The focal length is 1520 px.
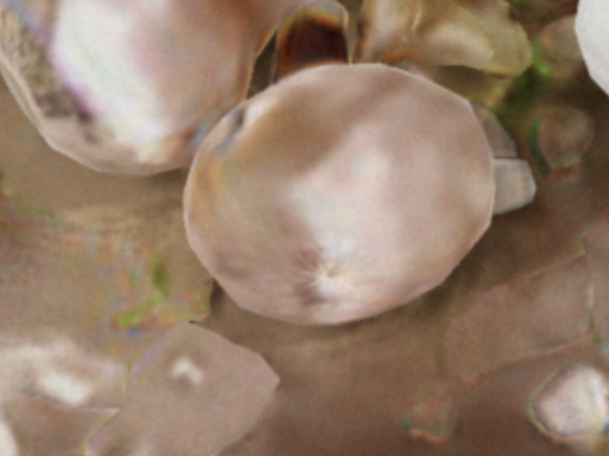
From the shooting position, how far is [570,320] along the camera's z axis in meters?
0.292

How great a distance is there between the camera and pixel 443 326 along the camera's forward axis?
29.7 cm

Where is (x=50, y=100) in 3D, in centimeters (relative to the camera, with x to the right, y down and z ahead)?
(-4.9, -2.5, 29.3)

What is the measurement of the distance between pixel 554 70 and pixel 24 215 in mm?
116

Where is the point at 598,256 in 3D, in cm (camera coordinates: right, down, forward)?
(5.8, 0.6, 29.7)

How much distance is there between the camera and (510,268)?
301 millimetres

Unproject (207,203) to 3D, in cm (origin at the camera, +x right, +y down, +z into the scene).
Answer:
(-1.8, -0.5, 28.0)

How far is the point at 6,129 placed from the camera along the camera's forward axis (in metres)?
0.336

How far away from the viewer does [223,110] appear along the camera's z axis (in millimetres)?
296

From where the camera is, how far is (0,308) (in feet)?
1.029

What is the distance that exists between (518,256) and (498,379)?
0.027 m

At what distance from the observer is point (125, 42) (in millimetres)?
284

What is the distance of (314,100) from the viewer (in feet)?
0.908

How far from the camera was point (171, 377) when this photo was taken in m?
0.296
